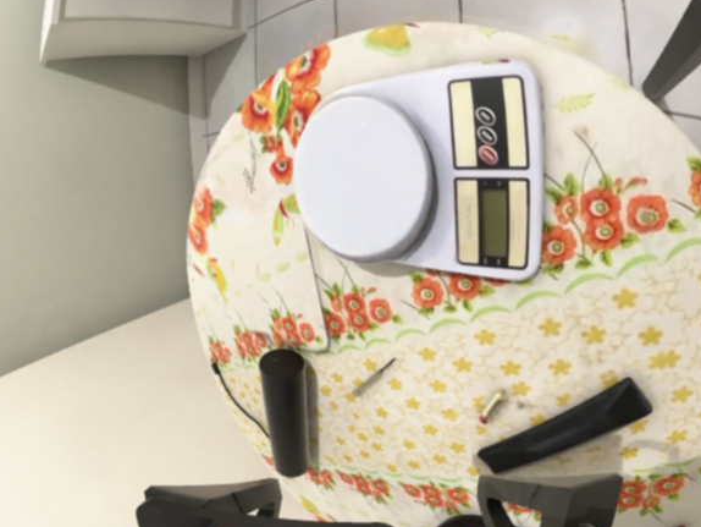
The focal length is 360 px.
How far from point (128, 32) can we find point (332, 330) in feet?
4.637

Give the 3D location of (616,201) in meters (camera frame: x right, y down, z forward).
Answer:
(0.179, -0.043, 0.192)

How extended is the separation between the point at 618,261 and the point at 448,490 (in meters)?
0.331

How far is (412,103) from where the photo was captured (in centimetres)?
24.7

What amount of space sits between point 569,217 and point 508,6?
2.759 ft

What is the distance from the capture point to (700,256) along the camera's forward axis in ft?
0.518

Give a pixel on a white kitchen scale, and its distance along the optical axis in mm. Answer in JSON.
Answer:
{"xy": [474, 125], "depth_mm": 227}

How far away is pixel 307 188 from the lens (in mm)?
319

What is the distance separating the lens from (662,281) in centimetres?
18.1

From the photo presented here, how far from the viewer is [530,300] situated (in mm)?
252

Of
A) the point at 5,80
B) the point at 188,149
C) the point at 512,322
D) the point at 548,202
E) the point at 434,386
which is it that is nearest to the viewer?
the point at 548,202

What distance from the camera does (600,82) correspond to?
175mm

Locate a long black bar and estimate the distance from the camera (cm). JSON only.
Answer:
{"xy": [523, 445], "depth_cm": 26.9}

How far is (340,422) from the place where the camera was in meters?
0.452

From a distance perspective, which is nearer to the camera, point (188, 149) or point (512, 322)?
point (512, 322)

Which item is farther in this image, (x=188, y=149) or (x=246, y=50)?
(x=188, y=149)

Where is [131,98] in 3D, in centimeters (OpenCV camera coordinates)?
(-104.1, -78.0, 134.3)

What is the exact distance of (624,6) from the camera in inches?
20.21

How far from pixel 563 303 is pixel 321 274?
24.7 cm
